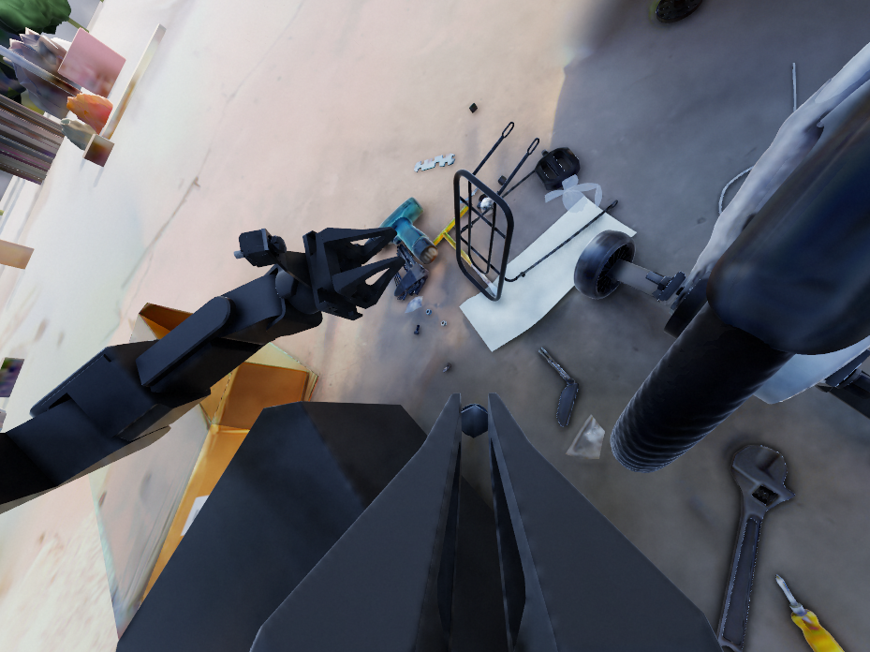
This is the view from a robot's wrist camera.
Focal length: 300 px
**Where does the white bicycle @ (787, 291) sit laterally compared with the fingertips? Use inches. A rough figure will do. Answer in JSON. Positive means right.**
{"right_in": 5}

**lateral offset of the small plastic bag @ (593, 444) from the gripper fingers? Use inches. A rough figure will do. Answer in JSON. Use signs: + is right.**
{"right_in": 7}

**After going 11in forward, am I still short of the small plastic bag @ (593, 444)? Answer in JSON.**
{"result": false}

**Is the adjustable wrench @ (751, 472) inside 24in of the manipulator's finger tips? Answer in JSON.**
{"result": true}

